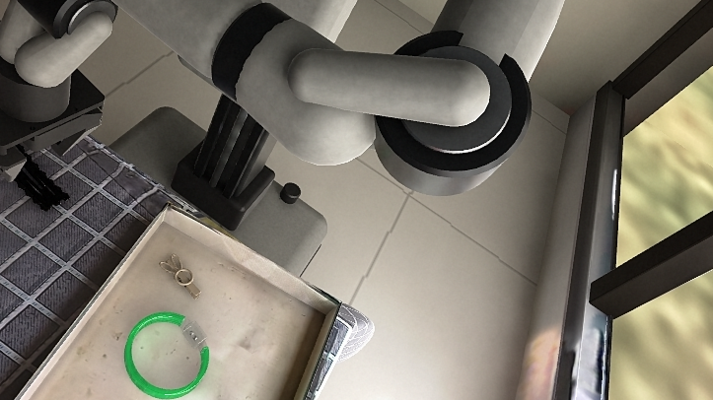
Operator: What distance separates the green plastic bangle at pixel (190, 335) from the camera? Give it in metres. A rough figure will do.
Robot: Close to 0.53 metres.
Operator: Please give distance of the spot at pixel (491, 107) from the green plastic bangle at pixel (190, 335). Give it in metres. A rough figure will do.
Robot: My estimate is 0.36 metres.
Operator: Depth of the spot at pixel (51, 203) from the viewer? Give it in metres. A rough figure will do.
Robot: The camera is 0.55 metres from the spot at pixel (51, 203).
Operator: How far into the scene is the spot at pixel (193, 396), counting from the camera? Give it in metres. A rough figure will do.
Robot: Around 0.52 metres.
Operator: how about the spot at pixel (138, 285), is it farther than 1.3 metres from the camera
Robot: no
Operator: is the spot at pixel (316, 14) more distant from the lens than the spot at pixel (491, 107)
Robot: yes
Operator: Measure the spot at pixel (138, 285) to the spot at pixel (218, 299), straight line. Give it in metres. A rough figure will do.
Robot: That's roughly 0.08 metres.
